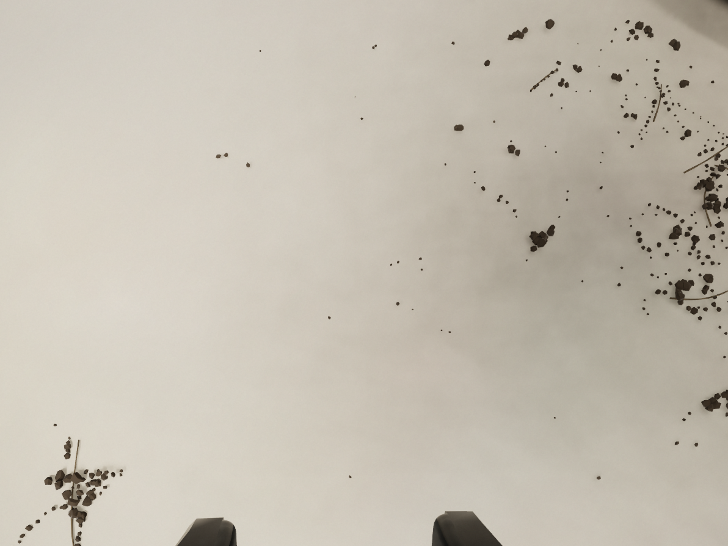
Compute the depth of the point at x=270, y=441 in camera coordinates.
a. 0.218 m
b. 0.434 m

a

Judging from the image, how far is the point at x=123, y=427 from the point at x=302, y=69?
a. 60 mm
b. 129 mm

b

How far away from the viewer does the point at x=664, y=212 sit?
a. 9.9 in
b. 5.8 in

a

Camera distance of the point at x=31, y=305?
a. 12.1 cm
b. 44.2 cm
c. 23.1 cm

c

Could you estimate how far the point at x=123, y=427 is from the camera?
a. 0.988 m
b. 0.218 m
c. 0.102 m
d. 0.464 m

b

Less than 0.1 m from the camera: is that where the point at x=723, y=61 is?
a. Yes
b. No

b

